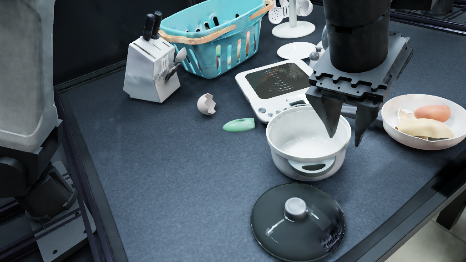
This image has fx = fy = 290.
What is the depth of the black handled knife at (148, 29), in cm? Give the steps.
True size ~ 5.7 cm
Opposite edges: (147, 41), (150, 13)
Apparent size = sqrt((150 - 147)**2 + (41 - 13)**2) = 28 px
Depth = focal length * true size / apparent size = 290 * 5.7 / 28 = 59.0 cm
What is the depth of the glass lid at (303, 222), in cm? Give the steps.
True size ~ 11.5 cm
Opposite edges: (250, 222), (345, 222)
Apparent size = 345 - 250 = 95 px
Depth = focal length * true size / apparent size = 290 * 11.5 / 95 = 35.1 cm
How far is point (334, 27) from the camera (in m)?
0.275
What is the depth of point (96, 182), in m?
0.487
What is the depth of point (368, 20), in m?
0.256
